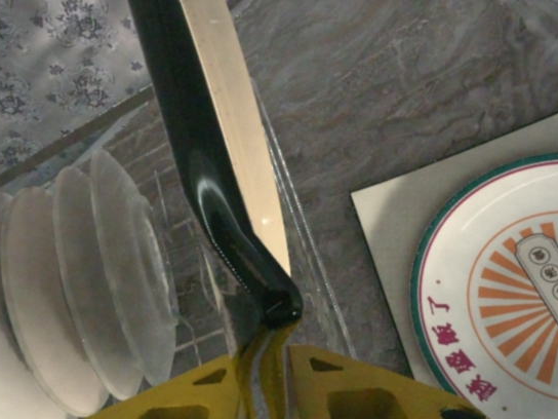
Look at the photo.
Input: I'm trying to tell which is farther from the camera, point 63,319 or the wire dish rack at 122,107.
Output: The wire dish rack at 122,107.
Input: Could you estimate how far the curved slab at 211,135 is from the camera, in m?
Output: 0.04 metres.
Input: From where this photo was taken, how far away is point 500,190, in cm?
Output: 33 centimetres.
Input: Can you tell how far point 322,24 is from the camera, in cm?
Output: 46 centimetres.
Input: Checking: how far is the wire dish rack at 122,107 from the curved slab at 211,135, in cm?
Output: 38 centimetres.
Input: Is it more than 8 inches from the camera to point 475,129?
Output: Yes.
